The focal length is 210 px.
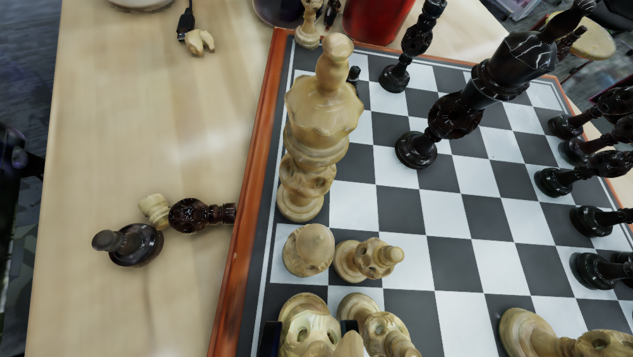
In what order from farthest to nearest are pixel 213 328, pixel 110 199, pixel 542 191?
pixel 542 191 → pixel 110 199 → pixel 213 328

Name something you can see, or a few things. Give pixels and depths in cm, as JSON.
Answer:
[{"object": "tall light chess king", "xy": [307, 175], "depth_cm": 10.3}, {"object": "tall dark king", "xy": [500, 71], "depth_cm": 11.0}, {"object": "light bishop", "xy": [312, 242], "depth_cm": 7.3}]

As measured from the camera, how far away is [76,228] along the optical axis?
0.154 meters

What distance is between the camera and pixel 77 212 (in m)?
0.158

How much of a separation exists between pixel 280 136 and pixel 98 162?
0.500 ft

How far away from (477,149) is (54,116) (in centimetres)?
39.3

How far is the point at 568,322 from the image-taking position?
160 millimetres

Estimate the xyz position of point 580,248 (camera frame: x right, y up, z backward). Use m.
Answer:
(0.230, -0.061, -0.187)

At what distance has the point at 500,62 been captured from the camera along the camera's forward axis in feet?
0.357

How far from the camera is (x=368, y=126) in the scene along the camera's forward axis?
0.672 feet

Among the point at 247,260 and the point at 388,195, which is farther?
the point at 388,195

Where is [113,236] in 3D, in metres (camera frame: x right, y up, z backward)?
(-0.122, -0.035, -0.125)

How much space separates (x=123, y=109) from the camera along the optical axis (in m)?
0.196

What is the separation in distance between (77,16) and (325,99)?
0.347 metres

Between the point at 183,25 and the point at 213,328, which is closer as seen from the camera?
the point at 213,328

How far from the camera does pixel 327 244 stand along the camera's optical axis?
75 millimetres

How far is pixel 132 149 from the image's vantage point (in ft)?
0.601
